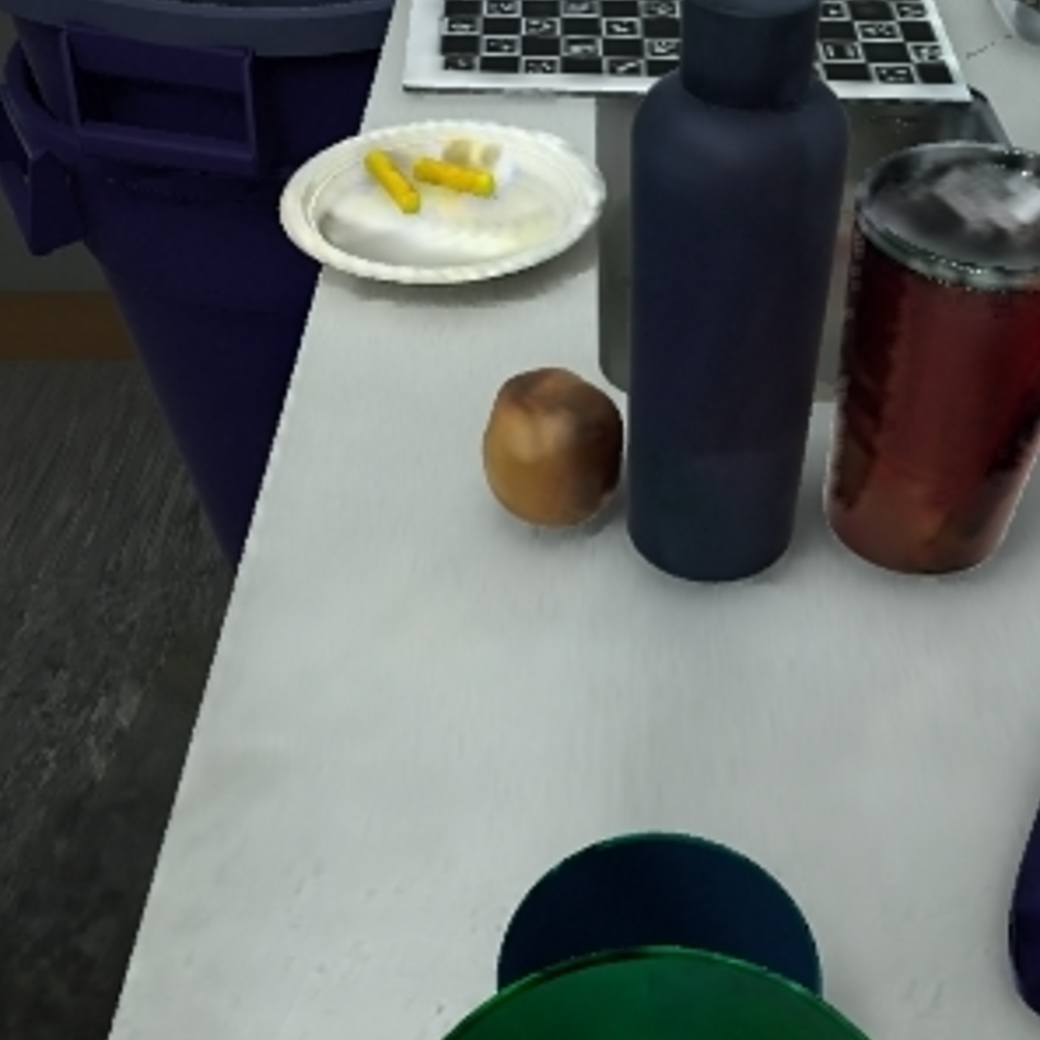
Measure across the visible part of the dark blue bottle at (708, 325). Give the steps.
True size ≈ 6.9 cm
Opposite edges: (627, 324), (822, 327)
Size in pixels = √((822 − 627)² + (327 − 324)²) = 195 px
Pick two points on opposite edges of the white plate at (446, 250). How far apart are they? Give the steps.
True size ≈ 17.7 cm
Opposite edges: (281, 203), (604, 203)
Size in pixels = 604 − 281 = 323 px
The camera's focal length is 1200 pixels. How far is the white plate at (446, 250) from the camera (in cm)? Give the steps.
Distance from the camera = focal length × true size ÷ size in pixels = 1200 × 17.7 ÷ 323 = 65.8 cm
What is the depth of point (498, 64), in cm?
81.9
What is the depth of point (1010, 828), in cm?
41.7
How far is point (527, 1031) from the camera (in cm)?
18.4
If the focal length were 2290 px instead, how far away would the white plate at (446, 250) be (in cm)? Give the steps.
Distance from the camera = focal length × true size ÷ size in pixels = 2290 × 17.7 ÷ 323 = 125.5 cm
